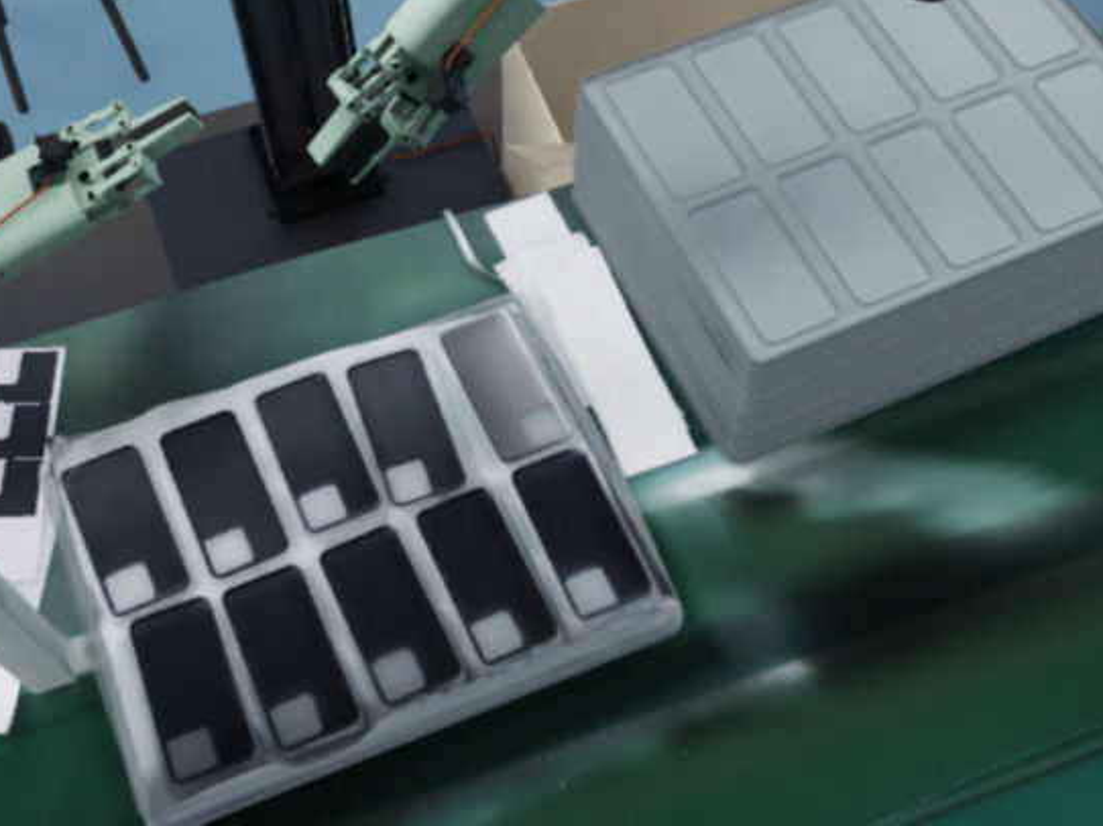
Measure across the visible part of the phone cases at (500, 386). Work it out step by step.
Real span ≈ 8.2 cm
Opposite edges: (470, 402), (539, 368)
Apparent span = √((539 − 470)² + (402 − 368)²) = 77 px
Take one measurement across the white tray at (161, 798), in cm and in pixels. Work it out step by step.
Real span ≈ 54.5 cm
Opposite edges: (85, 643), (622, 472)
Apparent span = √((622 − 85)² + (643 − 472)²) = 564 px
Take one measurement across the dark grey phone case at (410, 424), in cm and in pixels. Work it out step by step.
Real span ≈ 7.9 cm
Opposite edges: (368, 439), (441, 414)
Apparent span = √((441 − 368)² + (439 − 414)²) = 77 px
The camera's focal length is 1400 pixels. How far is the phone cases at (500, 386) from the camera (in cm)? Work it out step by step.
Depth = focal length × real span / apparent span = 1400 × 8.2 / 77 = 149.1 cm
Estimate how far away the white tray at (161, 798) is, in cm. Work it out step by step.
Depth = focal length × real span / apparent span = 1400 × 54.5 / 564 = 135.3 cm
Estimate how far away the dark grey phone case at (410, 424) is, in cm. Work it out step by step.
Depth = focal length × real span / apparent span = 1400 × 7.9 / 77 = 143.6 cm
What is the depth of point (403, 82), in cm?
108.2
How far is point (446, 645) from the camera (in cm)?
132.4
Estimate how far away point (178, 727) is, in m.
1.279
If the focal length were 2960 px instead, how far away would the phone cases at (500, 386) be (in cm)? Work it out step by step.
Depth = focal length × real span / apparent span = 2960 × 8.2 / 77 = 315.2 cm
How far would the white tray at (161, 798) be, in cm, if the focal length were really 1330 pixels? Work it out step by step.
Depth = focal length × real span / apparent span = 1330 × 54.5 / 564 = 128.5 cm
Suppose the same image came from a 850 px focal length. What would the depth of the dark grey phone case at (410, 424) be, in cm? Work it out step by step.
Depth = focal length × real span / apparent span = 850 × 7.9 / 77 = 87.2 cm
